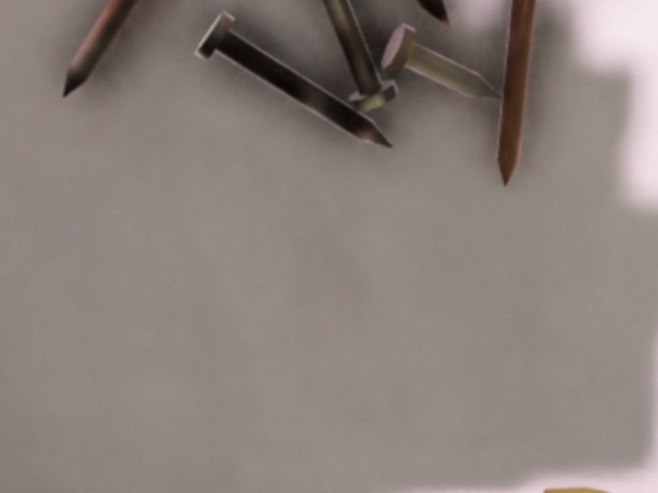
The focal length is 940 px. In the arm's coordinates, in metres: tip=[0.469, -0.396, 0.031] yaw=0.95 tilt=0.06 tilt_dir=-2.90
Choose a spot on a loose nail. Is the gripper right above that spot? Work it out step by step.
Loose nail: at (513, 103)
Spot straight below the gripper: (422, 310)
Gap right in the picture ~ 0.013 m
Gap up in the picture ~ 0.030 m
Picture right, in the arm's axes = (cos(yaw), sin(yaw)) = (cos(0.95), sin(0.95)) = (0.582, 0.813)
Picture up, in the arm's axes = (-sin(yaw), cos(yaw)) = (-0.813, 0.582)
Move = gap right * picture right + gap up * picture up = 0.013 * (0.582, 0.813) + 0.030 * (-0.813, 0.582) = (-0.017, 0.028) m
Target = tip + move = (0.469, -0.396) + (-0.017, 0.028) = (0.452, -0.368) m
Length of the move = sqrt((-0.017)**2 + 0.028**2) = 0.033 m
Lined up (within 0.02 m)? 0.033 >= 0.02, so no
